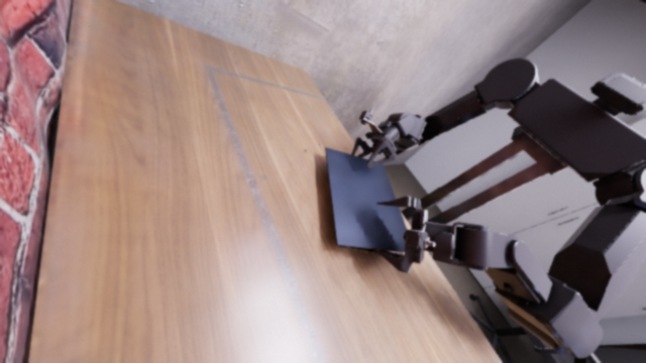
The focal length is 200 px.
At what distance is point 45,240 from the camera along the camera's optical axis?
233 mm

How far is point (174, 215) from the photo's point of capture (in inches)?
12.49

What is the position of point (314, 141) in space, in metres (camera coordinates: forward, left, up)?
(0.658, 0.029, 0.133)

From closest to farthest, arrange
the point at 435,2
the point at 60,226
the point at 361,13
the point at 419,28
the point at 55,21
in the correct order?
the point at 60,226, the point at 55,21, the point at 361,13, the point at 435,2, the point at 419,28

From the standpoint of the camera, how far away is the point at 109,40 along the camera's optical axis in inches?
18.12

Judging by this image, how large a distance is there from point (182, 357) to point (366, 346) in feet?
0.938

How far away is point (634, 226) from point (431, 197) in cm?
49.5

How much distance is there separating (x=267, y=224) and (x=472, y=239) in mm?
367

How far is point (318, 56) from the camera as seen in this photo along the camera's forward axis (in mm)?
993

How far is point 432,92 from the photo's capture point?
181.6cm

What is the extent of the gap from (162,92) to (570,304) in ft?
3.003

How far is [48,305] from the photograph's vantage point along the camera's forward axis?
0.208m

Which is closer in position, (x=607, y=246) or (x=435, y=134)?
(x=607, y=246)

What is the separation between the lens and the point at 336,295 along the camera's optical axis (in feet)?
1.243

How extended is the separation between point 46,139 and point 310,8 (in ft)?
2.931

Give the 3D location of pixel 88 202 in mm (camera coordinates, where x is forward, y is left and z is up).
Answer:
(273, 325, -29)

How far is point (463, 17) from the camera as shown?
124.6cm

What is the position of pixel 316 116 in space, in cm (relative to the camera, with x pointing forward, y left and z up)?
(77.2, 2.6, 25.5)

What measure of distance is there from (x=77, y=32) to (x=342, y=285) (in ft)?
2.570

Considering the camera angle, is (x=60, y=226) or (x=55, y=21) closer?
(x=60, y=226)

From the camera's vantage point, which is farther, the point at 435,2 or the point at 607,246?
the point at 435,2

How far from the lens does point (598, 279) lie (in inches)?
16.13

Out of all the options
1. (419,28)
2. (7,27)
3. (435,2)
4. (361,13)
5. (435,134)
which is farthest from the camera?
(419,28)
